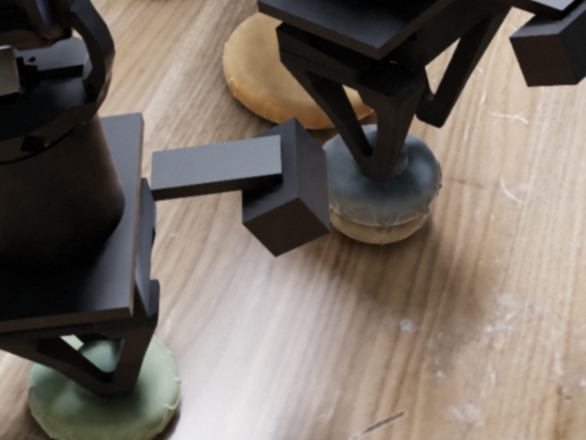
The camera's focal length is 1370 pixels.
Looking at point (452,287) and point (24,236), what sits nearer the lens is point (24,236).
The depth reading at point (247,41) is 74.9 centimetres.
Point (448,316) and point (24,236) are 23.8 centimetres apart.
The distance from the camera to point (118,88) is 74.2 centimetres.
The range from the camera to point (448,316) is 64.7 centimetres.
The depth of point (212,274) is 65.4 centimetres.
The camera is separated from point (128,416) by 57.3 centimetres.
